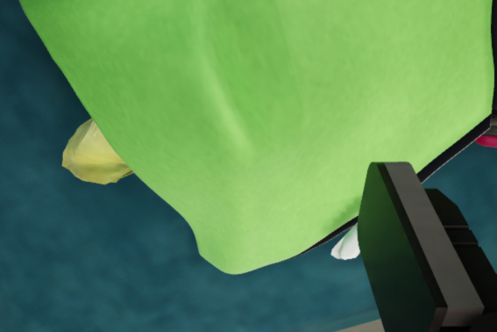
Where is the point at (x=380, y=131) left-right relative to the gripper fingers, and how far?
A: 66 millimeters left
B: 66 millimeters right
B
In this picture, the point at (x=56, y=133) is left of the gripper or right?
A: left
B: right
A
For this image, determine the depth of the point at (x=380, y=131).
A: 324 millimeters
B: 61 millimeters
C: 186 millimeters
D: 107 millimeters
C
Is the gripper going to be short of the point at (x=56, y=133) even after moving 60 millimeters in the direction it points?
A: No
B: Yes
B
